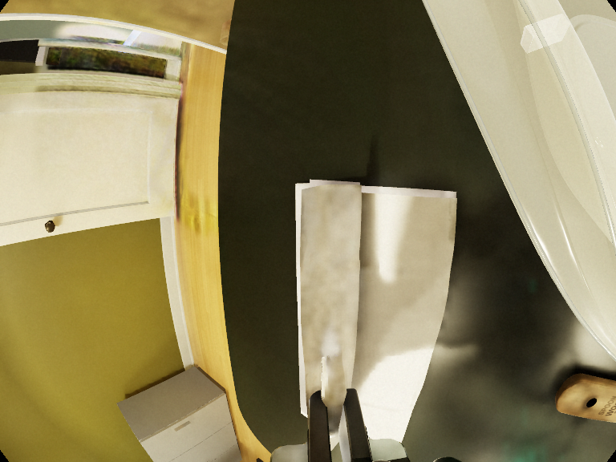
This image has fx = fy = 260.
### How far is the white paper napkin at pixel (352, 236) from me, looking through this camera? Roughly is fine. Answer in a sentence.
The depth at the white paper napkin at pixel (352, 236) is 11 cm.

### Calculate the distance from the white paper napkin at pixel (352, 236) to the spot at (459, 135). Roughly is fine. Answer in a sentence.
The distance from the white paper napkin at pixel (352, 236) to the spot at (459, 135) is 6 cm.

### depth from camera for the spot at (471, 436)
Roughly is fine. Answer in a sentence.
The camera is separated from the spot at (471, 436) by 9 cm.

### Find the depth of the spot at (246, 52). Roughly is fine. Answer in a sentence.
From the viewpoint of this photo, the spot at (246, 52) is 15 cm away.

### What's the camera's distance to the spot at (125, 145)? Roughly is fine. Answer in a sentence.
The camera sees the spot at (125, 145) at a depth of 131 cm.

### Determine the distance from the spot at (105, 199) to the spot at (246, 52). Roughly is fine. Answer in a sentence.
The spot at (105, 199) and the spot at (246, 52) are 166 cm apart.

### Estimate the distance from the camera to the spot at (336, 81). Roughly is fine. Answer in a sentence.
The distance from the camera to the spot at (336, 81) is 11 cm.

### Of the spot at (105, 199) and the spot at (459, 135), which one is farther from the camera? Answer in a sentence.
Comparing the spot at (105, 199) and the spot at (459, 135), the more distant object is the spot at (105, 199).

